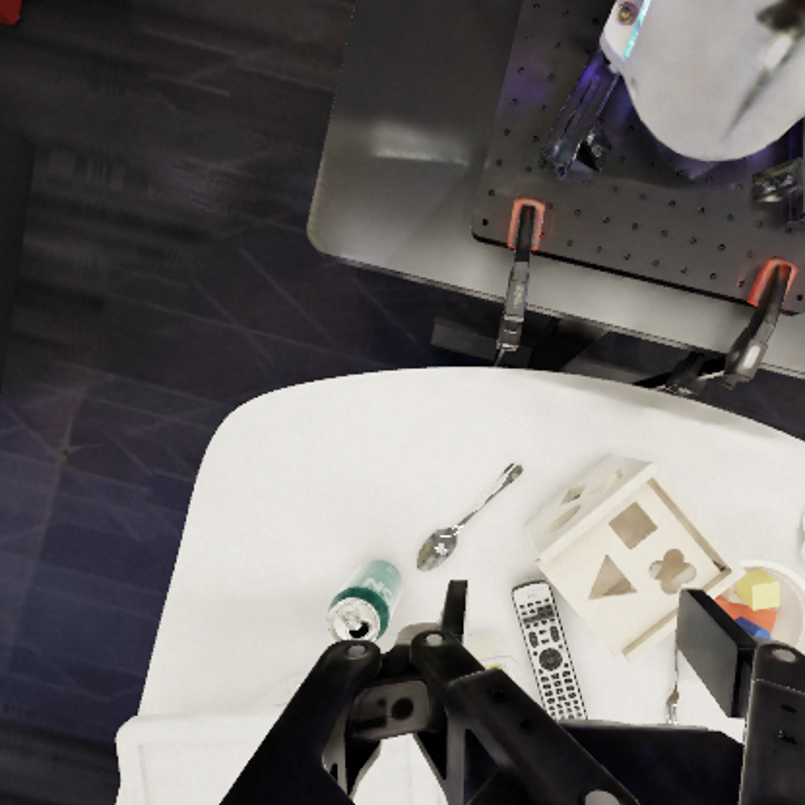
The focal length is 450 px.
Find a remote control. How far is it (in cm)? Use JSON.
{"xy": [555, 705], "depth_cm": 56.7}
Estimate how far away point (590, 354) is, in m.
1.28
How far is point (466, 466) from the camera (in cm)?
56.7
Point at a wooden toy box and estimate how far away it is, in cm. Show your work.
Location: (633, 610)
Edges: (569, 603), (688, 503)
Apparent size = √((688 − 569)² + (603 − 503)²) = 155 px
Real size ≈ 14.7 cm
Depth = focal length × real size ÷ apparent size = 450 × 14.7 ÷ 155 = 42.7 cm
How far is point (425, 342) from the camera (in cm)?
129.3
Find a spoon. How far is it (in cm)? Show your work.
Location: (425, 559)
Edges: (417, 568), (519, 465)
Apparent size = √((519 − 417)² + (568 − 465)²) = 145 px
Real size ≈ 17.8 cm
Depth = focal length × real size ÷ apparent size = 450 × 17.8 ÷ 145 = 55.2 cm
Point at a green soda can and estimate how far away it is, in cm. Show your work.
Location: (379, 582)
Edges: (338, 591), (393, 614)
Apparent size = √((393 − 338)² + (614 − 591)²) = 60 px
Real size ≈ 6.2 cm
Depth = focal length × real size ÷ apparent size = 450 × 6.2 ÷ 60 = 46.5 cm
